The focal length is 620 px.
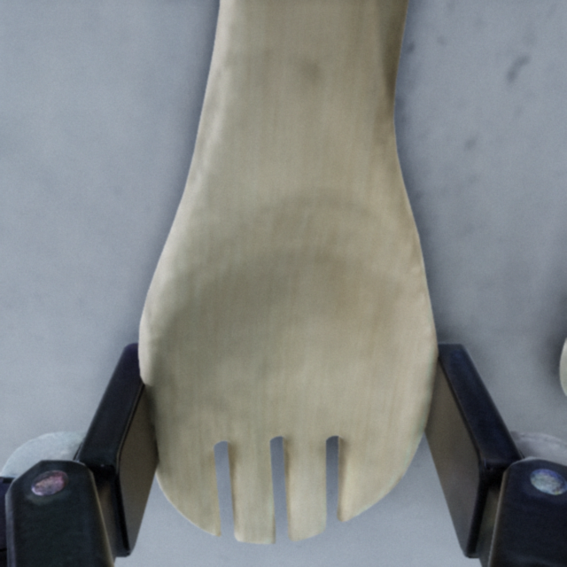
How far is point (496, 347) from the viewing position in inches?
5.51

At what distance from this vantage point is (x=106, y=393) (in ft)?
0.37

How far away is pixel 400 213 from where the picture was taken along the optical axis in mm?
104

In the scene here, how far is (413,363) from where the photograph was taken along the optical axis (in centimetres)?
12.3

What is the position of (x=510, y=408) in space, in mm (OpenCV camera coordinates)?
(55, 31, 151)

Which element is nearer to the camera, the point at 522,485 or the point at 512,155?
the point at 522,485

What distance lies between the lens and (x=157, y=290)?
4.11 inches

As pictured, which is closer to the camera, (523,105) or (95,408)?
(523,105)

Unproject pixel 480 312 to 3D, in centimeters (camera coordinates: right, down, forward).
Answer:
(4.3, 0.6, 13.4)

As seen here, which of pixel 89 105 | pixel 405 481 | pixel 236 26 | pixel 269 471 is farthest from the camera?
pixel 405 481

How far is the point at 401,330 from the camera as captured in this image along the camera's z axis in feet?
0.39

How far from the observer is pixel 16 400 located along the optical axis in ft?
0.48

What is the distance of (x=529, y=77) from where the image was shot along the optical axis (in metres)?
0.11

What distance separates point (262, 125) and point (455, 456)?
6.6 cm

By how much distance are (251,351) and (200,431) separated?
0.02 m

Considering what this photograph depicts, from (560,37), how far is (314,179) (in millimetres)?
47

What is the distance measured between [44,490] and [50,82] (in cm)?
6.5

